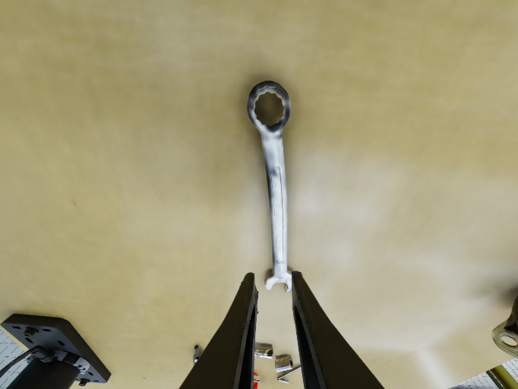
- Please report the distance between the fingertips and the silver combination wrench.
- 7.8 centimeters.
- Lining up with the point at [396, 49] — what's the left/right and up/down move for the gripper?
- Right: 5.9 centimeters; up: 11.2 centimeters.
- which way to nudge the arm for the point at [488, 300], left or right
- Right.
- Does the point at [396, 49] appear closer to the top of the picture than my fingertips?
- Yes.
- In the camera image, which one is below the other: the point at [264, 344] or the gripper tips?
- The point at [264, 344].
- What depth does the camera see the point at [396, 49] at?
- 8.3 centimeters.
